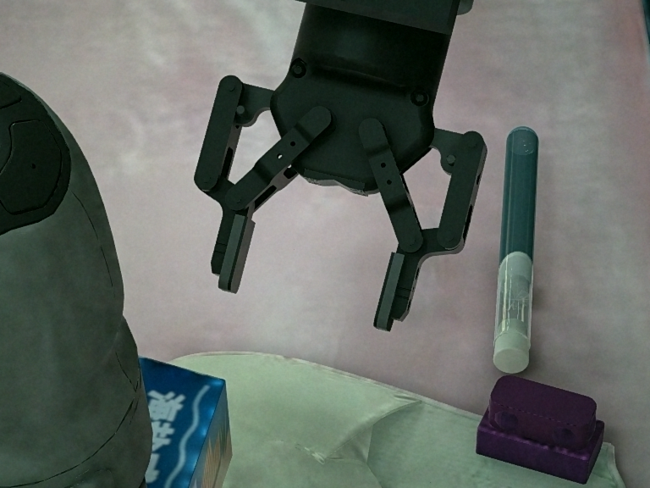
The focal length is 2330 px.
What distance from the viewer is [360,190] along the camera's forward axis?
1.15 meters

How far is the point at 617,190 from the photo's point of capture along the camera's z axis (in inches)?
56.49

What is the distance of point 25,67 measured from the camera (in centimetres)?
152.9

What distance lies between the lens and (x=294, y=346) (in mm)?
1330

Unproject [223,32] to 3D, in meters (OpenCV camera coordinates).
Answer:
(-0.068, -0.141, 1.558)

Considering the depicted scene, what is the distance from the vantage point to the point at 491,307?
1354mm

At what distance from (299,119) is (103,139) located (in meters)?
0.34

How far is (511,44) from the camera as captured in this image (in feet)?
5.08

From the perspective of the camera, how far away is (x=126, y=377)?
2.594 ft

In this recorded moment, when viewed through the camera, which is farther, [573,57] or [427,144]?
[573,57]

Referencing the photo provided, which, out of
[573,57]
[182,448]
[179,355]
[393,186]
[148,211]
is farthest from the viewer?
[573,57]

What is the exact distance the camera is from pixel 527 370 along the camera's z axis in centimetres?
131.5

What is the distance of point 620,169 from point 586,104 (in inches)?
2.67

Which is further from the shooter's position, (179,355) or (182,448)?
(179,355)

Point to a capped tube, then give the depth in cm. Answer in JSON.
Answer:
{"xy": [511, 290], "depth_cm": 133.5}

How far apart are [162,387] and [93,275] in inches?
12.15

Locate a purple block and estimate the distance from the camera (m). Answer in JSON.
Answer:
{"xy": [520, 412], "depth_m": 1.230}

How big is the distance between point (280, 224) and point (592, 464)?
0.886 ft

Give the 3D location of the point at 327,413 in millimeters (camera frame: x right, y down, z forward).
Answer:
(2, 91, 1247)
